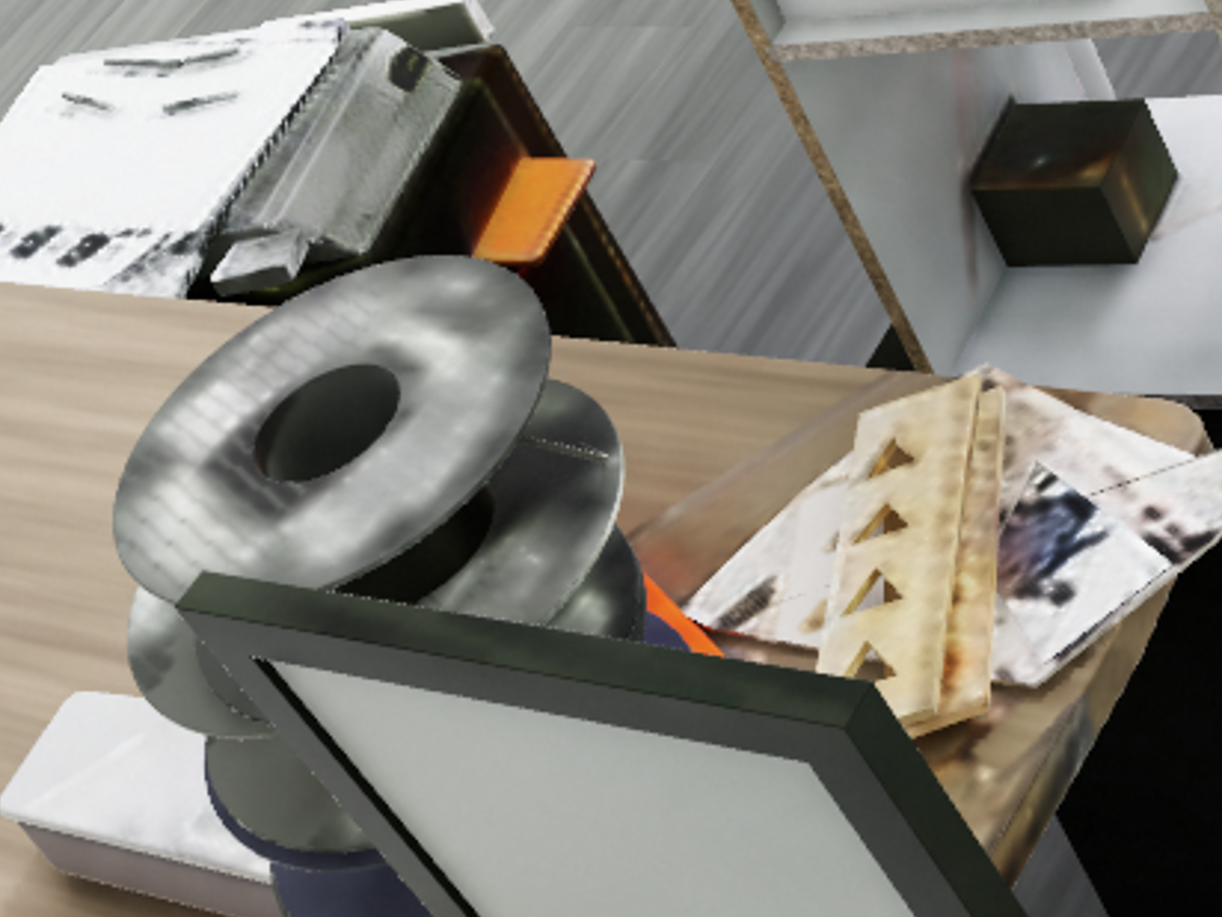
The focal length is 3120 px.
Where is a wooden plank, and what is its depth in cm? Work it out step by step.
Location: (932, 482)
Opposite edges: (837, 550), (996, 559)
Size in the image = √((996 − 837)² + (559 − 550)²) = 159 px
Physical size ≈ 8.3 cm
Depth = focal length × physical size ÷ size in the image = 3120 × 8.3 ÷ 159 = 162.9 cm
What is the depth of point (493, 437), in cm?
119.1
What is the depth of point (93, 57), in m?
3.04
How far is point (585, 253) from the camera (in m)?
2.95
